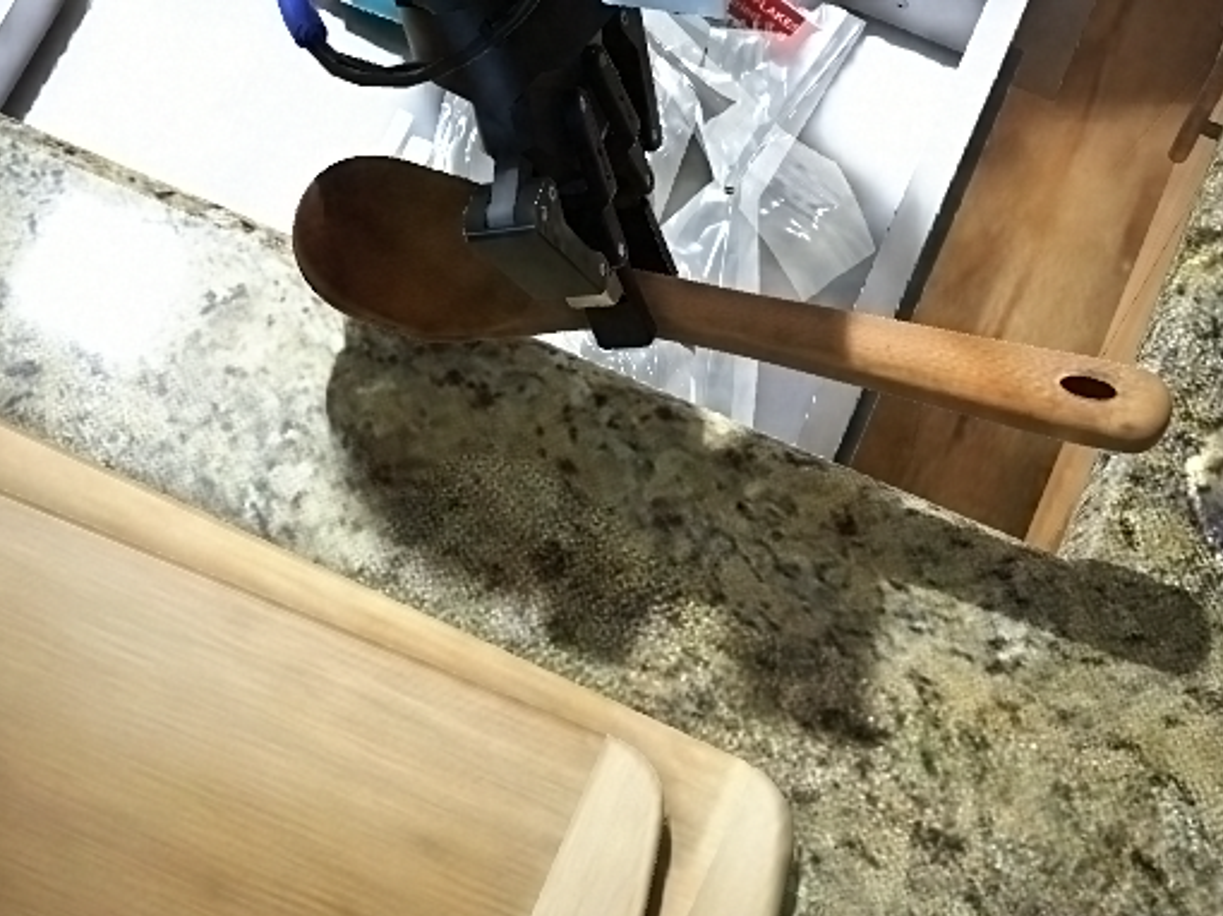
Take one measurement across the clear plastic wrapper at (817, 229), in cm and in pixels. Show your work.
Physical size ≈ 5.6 cm
Edges: (777, 167), (844, 270)
Size in the image = √((844 − 777)² + (270 − 167)²) = 123 px
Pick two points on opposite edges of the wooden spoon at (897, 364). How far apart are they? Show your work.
Physical size ≈ 2.7 cm
Edges: (892, 395), (906, 321)
Size in the image = √((906 − 892)² + (395 − 321)²) = 75 px
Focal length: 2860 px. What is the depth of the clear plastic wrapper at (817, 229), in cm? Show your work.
Depth = focal length × physical size / size in the image = 2860 × 5.6 / 123 = 130.2 cm
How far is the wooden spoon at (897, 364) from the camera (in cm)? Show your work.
Depth = focal length × physical size / size in the image = 2860 × 2.7 / 75 = 103.0 cm
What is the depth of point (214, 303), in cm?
109.1
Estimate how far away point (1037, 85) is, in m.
1.331
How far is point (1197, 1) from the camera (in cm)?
218.3
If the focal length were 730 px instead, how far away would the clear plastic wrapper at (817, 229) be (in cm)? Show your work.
Depth = focal length × physical size / size in the image = 730 × 5.6 / 123 = 33.2 cm
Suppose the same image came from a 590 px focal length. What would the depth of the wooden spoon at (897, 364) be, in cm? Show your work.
Depth = focal length × physical size / size in the image = 590 × 2.7 / 75 = 21.2 cm
